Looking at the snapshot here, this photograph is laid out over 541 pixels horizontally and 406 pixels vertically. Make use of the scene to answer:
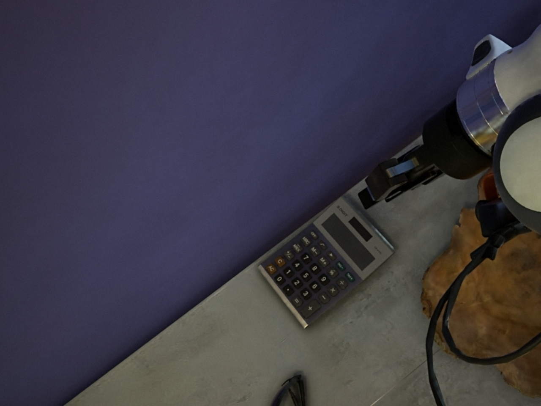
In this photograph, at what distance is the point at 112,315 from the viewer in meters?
0.68

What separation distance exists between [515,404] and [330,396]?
0.644ft

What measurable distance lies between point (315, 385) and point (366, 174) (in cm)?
30.7

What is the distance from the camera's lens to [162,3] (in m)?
0.41

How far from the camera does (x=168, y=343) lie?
2.430 feet

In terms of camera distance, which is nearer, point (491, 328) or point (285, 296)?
point (491, 328)

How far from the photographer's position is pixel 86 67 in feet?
1.35

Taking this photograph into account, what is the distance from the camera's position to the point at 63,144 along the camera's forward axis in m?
0.45

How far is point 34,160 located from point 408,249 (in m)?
0.46

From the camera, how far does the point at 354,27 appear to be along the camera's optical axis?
57.7 centimetres

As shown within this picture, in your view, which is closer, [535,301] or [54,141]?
[54,141]

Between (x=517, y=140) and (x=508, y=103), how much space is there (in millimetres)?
110

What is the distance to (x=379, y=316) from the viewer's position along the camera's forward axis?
70.5 cm

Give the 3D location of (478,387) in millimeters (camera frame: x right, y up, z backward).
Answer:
(226, -200, -652)

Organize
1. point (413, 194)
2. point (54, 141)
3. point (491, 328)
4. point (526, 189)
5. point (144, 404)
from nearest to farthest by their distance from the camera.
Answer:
1. point (526, 189)
2. point (54, 141)
3. point (491, 328)
4. point (144, 404)
5. point (413, 194)

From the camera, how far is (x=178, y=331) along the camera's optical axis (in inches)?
29.32

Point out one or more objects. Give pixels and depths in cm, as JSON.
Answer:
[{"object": "black sunglasses", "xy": [292, 380], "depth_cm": 67.2}, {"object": "grey calculator", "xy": [356, 255], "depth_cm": 72.3}]

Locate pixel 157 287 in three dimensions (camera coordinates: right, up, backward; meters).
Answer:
(-0.130, -0.098, -0.696)
